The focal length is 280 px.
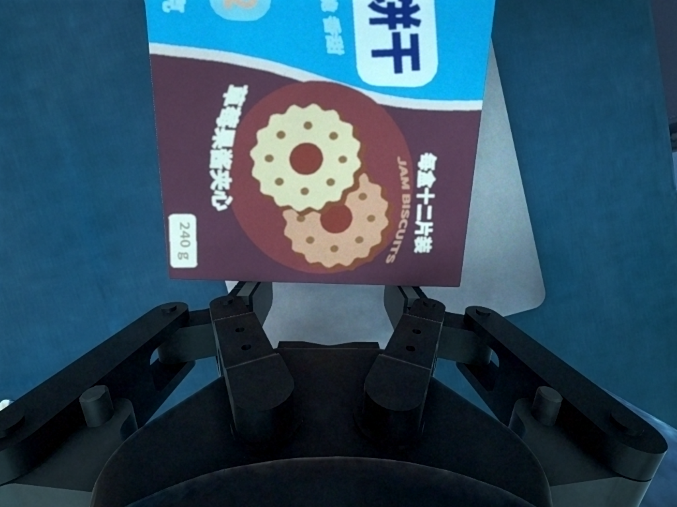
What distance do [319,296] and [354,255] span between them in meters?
0.072

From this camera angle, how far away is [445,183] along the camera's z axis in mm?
120

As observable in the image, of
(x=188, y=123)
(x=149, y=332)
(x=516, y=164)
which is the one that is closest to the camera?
(x=149, y=332)

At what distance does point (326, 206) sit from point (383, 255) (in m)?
0.033

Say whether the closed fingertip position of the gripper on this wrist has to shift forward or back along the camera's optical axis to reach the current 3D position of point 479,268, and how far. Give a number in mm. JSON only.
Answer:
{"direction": "forward", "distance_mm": 39}

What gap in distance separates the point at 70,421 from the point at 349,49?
5.65 inches

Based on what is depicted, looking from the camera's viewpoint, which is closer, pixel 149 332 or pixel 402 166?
pixel 149 332

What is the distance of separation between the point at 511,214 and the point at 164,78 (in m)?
0.209

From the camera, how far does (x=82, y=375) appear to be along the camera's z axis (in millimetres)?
67

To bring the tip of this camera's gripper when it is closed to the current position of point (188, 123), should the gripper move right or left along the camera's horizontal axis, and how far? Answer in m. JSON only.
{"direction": "left", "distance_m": 0.057}

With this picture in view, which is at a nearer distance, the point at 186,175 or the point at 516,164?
the point at 186,175

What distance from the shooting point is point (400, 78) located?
0.372 ft

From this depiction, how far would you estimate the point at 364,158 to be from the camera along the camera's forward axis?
11.8cm

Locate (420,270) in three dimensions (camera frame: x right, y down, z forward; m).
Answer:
(0.037, 0.008, 0.125)

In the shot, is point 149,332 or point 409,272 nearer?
point 149,332

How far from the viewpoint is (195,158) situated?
0.117m

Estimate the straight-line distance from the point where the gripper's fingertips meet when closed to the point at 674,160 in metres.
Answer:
0.817

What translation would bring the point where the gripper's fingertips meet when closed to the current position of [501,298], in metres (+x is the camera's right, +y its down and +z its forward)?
(0.119, 0.013, 0.041)

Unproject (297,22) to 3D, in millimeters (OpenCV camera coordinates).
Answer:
(-16, -92, 110)

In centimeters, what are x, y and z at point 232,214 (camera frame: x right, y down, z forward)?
(-4.6, -1.7, 12.1)

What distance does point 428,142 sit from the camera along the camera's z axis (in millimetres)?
117

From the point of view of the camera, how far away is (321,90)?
11.4 centimetres

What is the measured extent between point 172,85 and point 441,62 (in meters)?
0.110

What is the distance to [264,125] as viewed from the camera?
11.5 centimetres

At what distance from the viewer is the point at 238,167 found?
0.118 m

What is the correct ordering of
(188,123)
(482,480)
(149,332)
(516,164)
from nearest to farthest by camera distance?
1. (482,480)
2. (149,332)
3. (188,123)
4. (516,164)

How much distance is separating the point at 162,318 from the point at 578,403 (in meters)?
0.119
